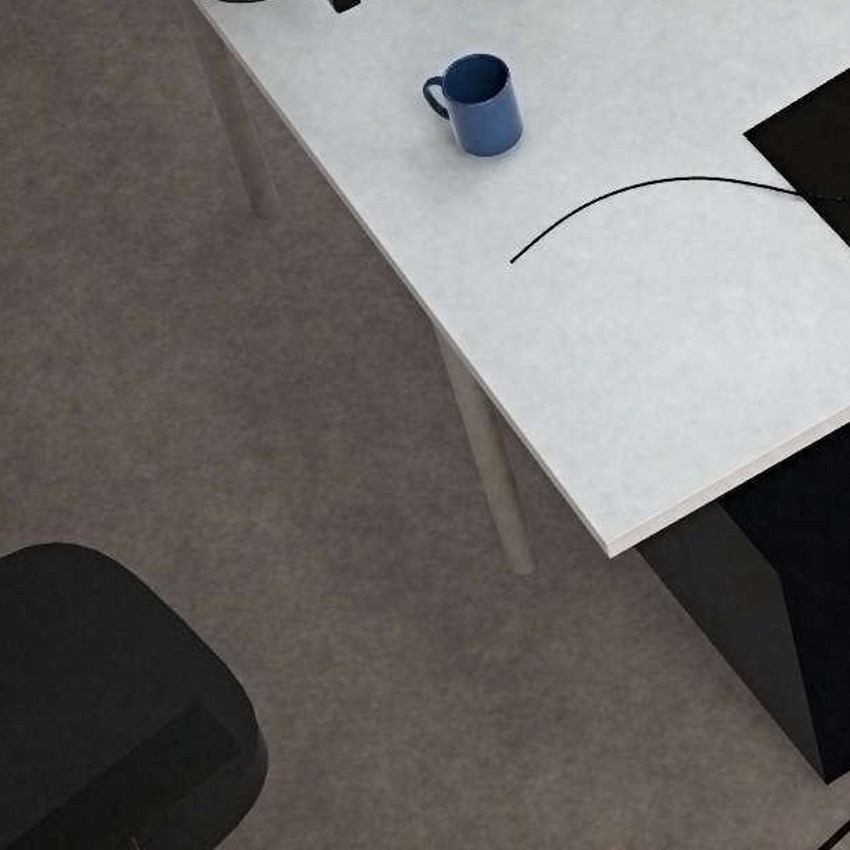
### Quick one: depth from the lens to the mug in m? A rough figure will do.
4.7

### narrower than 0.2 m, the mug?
yep

